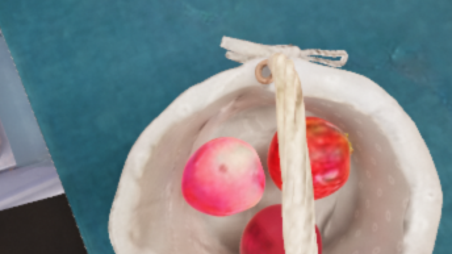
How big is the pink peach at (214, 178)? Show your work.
Actual size ≈ 7.4 cm
Edges: (181, 190), (261, 164)
Apparent size = √((261 − 181)² + (190 − 164)²) = 84 px
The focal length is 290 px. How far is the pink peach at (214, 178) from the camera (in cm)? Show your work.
Depth = focal length × actual size ÷ apparent size = 290 × 7.4 ÷ 84 = 25.5 cm
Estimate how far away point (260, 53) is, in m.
0.22
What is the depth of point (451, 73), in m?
0.32
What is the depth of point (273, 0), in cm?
33.3
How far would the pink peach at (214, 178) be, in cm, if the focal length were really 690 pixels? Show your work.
Depth = focal length × actual size ÷ apparent size = 690 × 7.4 ÷ 84 = 60.8 cm
